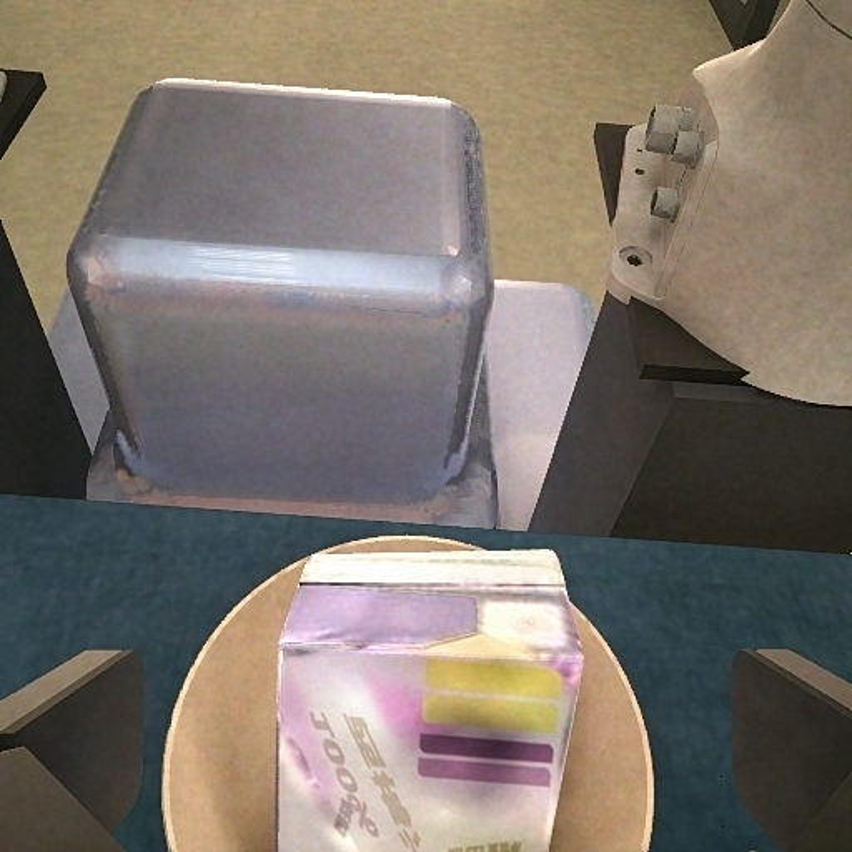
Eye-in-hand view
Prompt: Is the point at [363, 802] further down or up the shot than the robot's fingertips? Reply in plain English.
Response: In the shot, the point at [363, 802] appears further down.

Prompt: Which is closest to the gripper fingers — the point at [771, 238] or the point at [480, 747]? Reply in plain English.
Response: It would be the point at [480, 747].

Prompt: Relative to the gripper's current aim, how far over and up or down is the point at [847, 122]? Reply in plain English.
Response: Translate 15.1 cm to the right and 15.7 cm up.

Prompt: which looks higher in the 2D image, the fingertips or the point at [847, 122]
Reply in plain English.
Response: In the 2D image, the point at [847, 122] appears higher than the fingertips.

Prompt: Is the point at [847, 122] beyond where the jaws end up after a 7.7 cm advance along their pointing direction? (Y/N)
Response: Y

